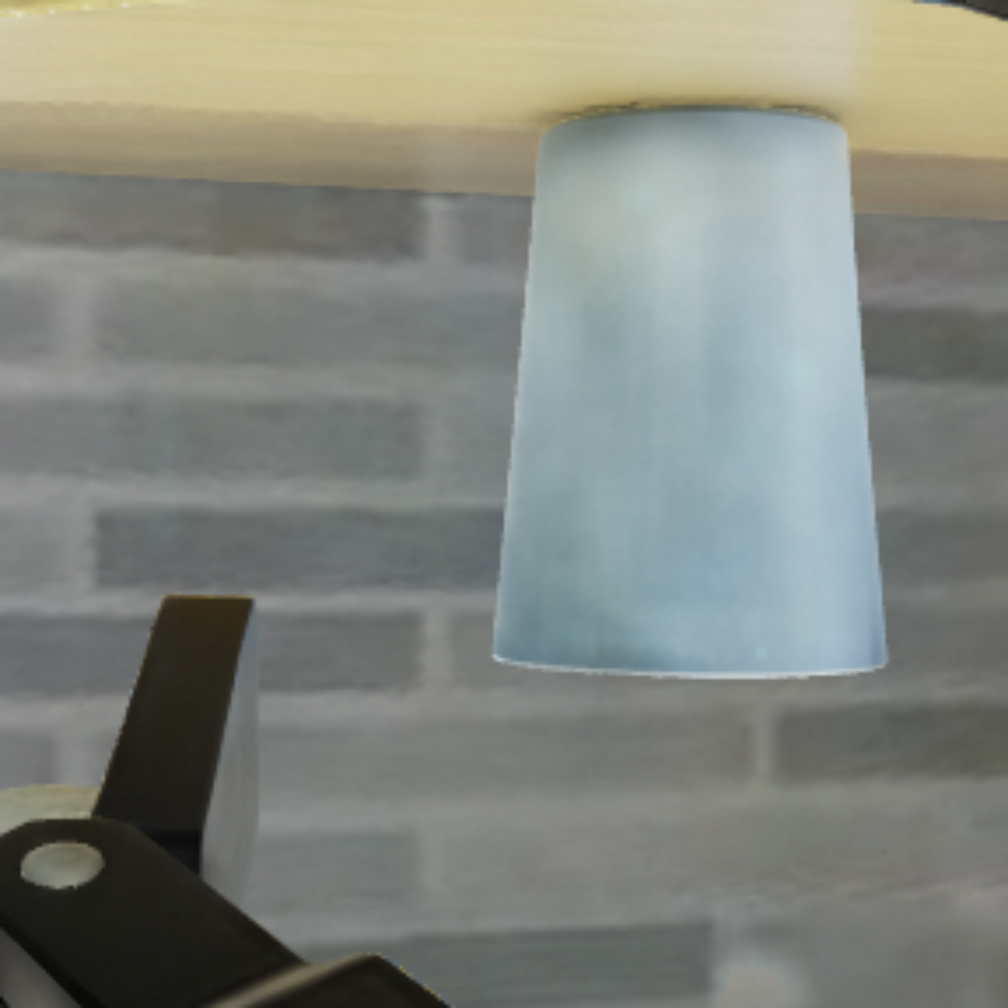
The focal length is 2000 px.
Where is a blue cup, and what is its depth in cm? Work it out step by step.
Pixel: (715, 285)
Edges: (691, 105), (691, 675)
Size in pixels = 675 - 105 = 570 px
Physical size ≈ 6.5 cm
Depth = focal length * physical size / size in pixels = 2000 * 6.5 / 570 = 22.8 cm
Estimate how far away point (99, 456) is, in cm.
29.5
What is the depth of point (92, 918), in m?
0.108
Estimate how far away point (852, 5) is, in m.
0.185
